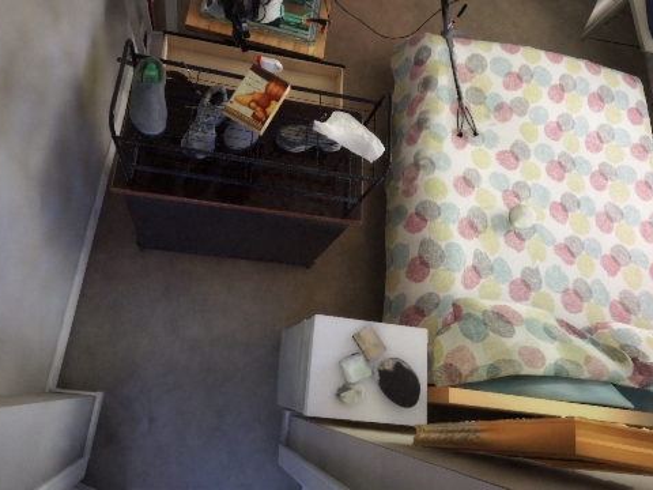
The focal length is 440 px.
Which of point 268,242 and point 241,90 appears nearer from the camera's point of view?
point 241,90

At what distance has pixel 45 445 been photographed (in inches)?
50.77

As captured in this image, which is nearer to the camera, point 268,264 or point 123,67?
point 123,67

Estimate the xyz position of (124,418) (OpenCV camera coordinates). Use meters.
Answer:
(-0.931, 0.799, 1.950)

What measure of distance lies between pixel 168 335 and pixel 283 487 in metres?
0.905

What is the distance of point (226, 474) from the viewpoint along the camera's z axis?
6.588 ft

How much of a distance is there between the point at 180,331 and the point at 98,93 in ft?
3.892

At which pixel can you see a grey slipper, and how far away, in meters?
[147,105], 1.184 meters

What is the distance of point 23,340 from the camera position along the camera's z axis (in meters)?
1.517

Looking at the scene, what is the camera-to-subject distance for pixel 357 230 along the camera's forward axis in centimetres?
257.0

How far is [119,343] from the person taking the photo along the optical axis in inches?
80.07

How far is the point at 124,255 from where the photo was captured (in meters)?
2.159

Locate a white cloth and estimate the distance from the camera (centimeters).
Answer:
(366, 140), 141.0 centimeters

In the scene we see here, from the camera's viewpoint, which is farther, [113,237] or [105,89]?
[113,237]

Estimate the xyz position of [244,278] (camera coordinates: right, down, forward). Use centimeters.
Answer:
(-43.9, 17.6, 230.1)

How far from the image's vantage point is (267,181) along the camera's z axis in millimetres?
1640

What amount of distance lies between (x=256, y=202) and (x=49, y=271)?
0.890 meters

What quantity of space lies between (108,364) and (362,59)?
2394mm

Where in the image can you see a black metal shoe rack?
(377,104)

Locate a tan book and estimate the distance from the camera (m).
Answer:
(370, 336), 1.675 m

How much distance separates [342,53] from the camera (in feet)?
9.593
